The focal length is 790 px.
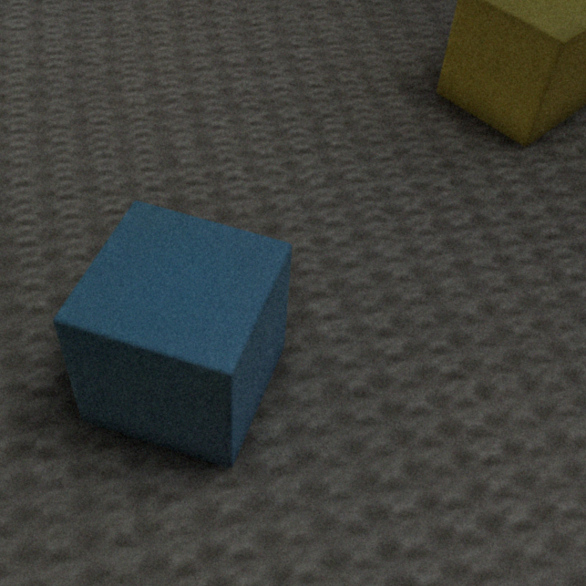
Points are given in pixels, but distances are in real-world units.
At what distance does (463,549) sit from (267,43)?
0.183 metres

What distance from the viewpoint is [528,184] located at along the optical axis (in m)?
0.232

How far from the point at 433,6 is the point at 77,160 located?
14.7 centimetres

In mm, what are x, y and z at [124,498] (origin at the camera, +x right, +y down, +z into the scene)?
(-34, 42, 160)

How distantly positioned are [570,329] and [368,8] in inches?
5.98

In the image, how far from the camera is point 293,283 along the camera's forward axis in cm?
20.1

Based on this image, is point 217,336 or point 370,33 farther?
point 370,33

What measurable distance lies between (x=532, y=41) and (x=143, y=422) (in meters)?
0.150

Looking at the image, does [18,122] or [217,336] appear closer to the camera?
[217,336]

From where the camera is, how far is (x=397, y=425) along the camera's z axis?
0.575 feet

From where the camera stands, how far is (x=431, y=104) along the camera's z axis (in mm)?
255

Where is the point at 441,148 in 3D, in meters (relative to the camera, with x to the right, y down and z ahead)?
(0.045, -0.044, 0.241)

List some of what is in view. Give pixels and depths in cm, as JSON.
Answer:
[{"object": "yellow cube", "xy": [524, 50], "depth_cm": 22.6}, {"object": "blue cube", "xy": [153, 301], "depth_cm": 14.9}]

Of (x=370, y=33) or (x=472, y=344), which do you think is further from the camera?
(x=370, y=33)

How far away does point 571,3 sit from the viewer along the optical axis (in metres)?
0.229

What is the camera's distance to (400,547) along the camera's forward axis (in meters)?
0.156

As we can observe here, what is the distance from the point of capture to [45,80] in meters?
0.251

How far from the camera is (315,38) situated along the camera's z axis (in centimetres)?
27.6
